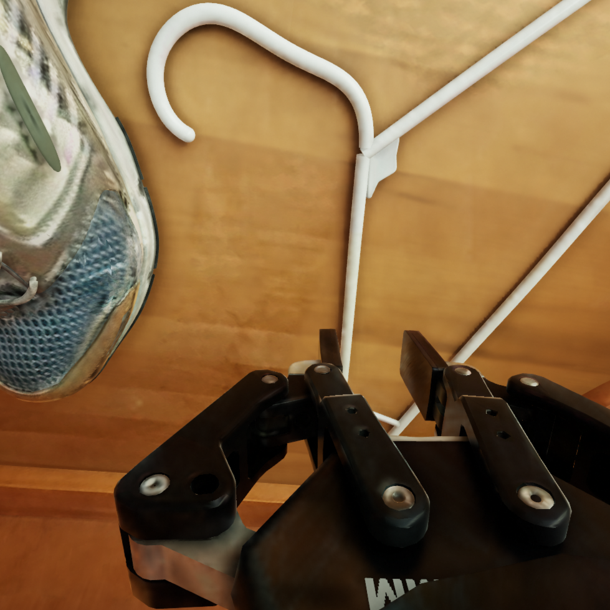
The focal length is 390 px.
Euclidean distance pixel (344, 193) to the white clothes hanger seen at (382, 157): 2.6 centimetres.
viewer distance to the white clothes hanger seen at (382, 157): 19.1 centimetres.
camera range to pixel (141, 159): 19.2 centimetres.
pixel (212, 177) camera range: 19.8 centimetres.
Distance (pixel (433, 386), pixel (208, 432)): 8.0 centimetres.
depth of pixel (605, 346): 26.8 centimetres.
